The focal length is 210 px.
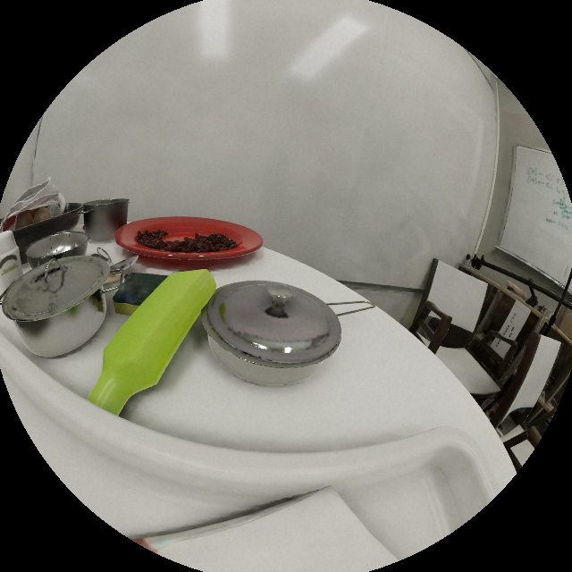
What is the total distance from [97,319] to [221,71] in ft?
2.219

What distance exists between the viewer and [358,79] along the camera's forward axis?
1.370ft

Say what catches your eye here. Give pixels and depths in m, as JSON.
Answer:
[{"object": "steel pan", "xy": [259, 372], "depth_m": 0.107}, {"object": "armchair", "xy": [456, 306], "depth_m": 0.871}, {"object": "steel pot", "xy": [84, 315], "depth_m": 0.088}]

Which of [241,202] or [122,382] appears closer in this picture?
[122,382]

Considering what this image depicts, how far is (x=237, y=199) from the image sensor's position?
548 mm

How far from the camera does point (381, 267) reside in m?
0.829

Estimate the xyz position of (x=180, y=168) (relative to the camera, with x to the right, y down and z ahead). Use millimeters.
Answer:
(-295, -328, 453)

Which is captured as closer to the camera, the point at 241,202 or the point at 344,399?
the point at 344,399

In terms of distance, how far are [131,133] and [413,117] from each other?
1.012 meters

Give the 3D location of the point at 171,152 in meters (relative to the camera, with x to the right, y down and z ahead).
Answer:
(-0.319, -0.371, 0.422)

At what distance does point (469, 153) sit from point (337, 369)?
4.651 feet

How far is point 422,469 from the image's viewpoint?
61 millimetres

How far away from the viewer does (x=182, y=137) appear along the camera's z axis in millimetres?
411

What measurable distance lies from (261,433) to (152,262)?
241 mm

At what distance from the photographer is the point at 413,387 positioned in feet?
0.438

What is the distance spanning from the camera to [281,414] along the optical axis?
0.101 metres

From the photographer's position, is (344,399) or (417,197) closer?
(344,399)

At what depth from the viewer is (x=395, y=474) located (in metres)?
0.057
